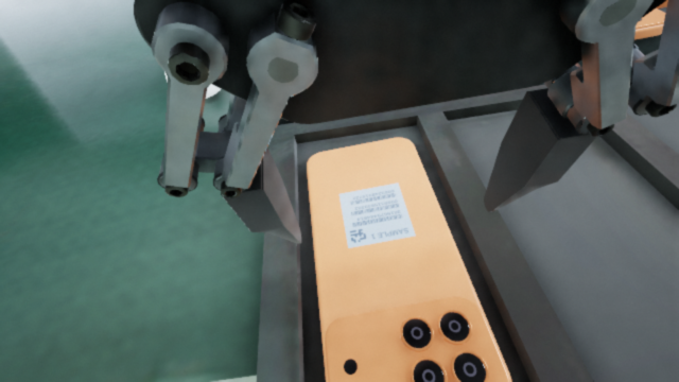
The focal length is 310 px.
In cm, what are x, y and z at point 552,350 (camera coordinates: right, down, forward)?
(8.9, 6.7, 13.0)

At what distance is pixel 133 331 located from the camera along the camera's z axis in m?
0.180

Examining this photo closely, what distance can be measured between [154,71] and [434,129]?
345 millimetres

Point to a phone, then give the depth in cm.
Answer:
[387,256], 16.7 cm

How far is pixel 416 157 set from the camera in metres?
0.208

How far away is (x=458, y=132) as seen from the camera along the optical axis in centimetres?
23.2

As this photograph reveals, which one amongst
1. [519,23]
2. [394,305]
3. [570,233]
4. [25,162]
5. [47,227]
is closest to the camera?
[519,23]

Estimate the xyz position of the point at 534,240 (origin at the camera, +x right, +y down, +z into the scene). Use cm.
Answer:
(10.7, 2.7, 17.2)

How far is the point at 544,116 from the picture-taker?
94mm

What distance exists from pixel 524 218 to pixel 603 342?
0.067m

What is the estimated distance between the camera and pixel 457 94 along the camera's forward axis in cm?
6.7

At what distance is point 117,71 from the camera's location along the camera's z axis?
38.8cm

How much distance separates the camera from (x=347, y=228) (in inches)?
7.11

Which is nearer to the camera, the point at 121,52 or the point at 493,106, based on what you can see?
the point at 493,106

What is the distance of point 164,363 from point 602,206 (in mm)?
259

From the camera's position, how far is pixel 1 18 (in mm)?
579

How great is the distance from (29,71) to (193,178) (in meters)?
0.532

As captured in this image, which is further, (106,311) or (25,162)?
(25,162)
